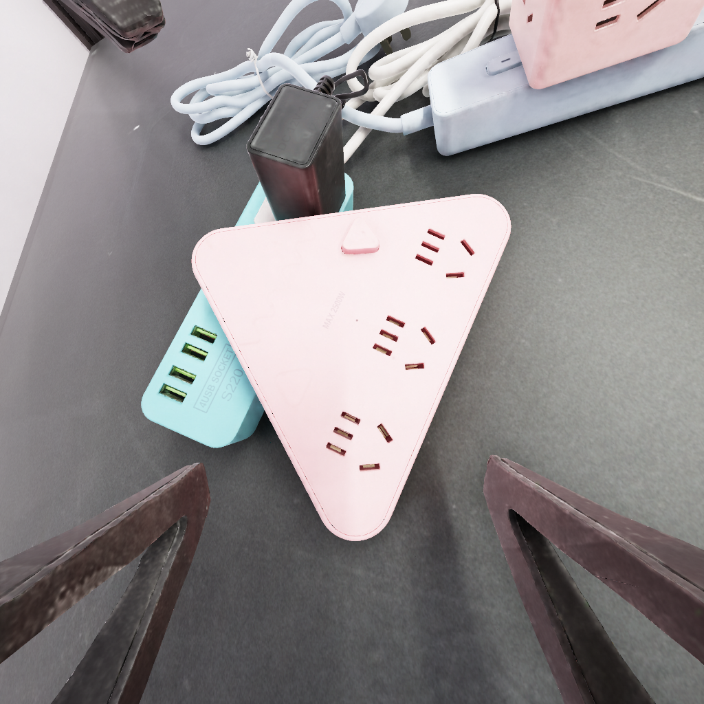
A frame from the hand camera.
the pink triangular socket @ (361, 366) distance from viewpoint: 115 millimeters.
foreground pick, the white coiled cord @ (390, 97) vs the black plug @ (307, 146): The black plug.
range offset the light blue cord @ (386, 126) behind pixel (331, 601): 51 millimeters.
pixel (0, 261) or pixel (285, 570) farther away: Pixel (0, 261).
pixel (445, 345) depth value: 117 millimeters.
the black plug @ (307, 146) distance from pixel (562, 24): 116 millimeters.
